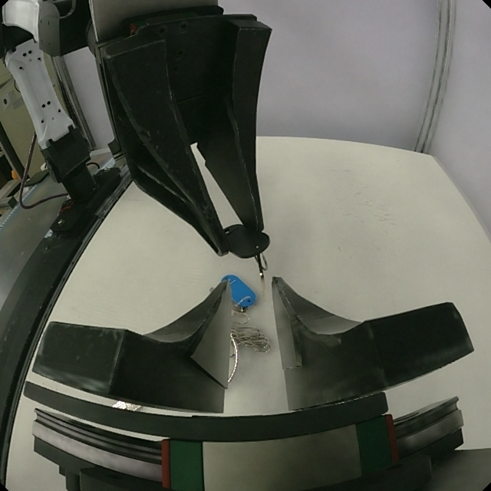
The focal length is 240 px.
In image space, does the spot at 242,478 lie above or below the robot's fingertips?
Below.
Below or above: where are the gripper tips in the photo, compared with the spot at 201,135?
Below.
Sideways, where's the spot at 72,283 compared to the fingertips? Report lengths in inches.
10.2 in to the left.
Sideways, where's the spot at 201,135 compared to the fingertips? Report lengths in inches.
1.2 in to the left.
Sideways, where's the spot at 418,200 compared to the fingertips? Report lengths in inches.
12.3 in to the right.
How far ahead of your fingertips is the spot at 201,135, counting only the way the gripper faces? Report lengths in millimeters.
Around 71 mm.
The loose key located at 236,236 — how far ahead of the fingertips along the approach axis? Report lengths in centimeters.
Around 2.5 cm.
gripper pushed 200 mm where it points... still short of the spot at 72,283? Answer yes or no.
No.
